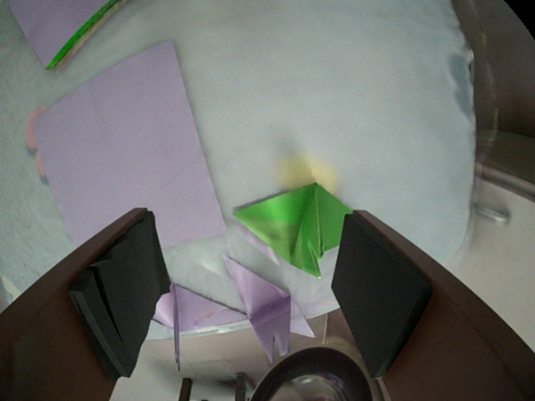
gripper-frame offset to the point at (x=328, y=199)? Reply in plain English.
The hand-frame displacement from the fingertips to the point at (x=328, y=199) is 5.9 centimeters right, 1.4 centimeters down and 10.4 centimeters forward.
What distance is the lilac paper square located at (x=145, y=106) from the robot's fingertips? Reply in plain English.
Measured from the fingertips, the lilac paper square located at (x=145, y=106) is 13.8 centimeters away.
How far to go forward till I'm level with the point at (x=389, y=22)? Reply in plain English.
In the pointing direction, the distance still to close between the jaws and the point at (x=389, y=22) is 10.5 centimeters.
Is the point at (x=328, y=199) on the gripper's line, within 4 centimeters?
No.
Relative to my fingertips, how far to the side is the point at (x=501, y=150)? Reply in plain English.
The lateral shift required before the jaws line up with the point at (x=501, y=150) is 38.9 centimeters right.
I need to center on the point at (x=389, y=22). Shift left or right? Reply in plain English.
The point at (x=389, y=22) lies to the gripper's right.
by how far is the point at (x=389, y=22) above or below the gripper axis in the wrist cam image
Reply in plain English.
In the end effector's frame, the point at (x=389, y=22)'s up/down displacement from the approach line is 13.7 centimeters up.
